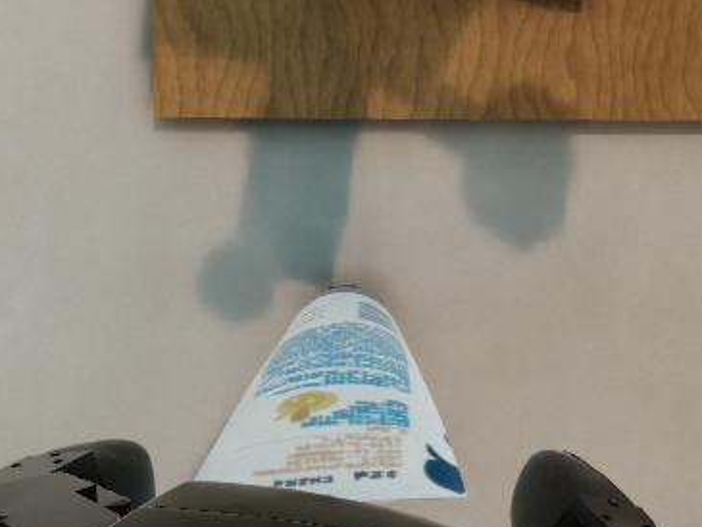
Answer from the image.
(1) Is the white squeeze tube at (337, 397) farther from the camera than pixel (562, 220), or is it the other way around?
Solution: Pixel (562, 220)
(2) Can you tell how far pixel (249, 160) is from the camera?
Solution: Around 0.331 metres
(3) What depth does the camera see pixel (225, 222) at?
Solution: Around 0.335 metres
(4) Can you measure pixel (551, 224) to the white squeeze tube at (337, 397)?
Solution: Around 0.142 metres
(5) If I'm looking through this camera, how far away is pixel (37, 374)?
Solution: Around 0.345 metres
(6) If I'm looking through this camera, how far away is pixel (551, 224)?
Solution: Around 0.333 metres
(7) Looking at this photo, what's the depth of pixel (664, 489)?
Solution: Around 0.349 metres
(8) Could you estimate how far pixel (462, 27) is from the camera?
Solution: Around 0.314 metres
